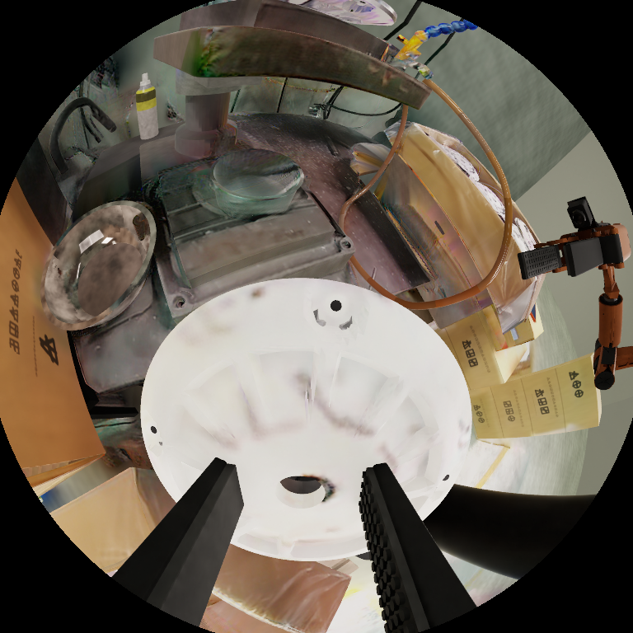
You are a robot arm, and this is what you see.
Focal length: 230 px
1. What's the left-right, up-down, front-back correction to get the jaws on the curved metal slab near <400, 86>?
I'd say 0.08 m to the right, 0.25 m up and 0.05 m forward.
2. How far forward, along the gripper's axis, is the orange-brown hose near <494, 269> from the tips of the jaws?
0.14 m in the pointing direction.
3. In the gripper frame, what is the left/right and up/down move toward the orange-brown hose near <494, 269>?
The alignment correction needed for the orange-brown hose near <494, 269> in the gripper frame is 0.21 m to the right and 0.11 m up.
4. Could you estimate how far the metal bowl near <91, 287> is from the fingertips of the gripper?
Around 0.41 m, I'd say.
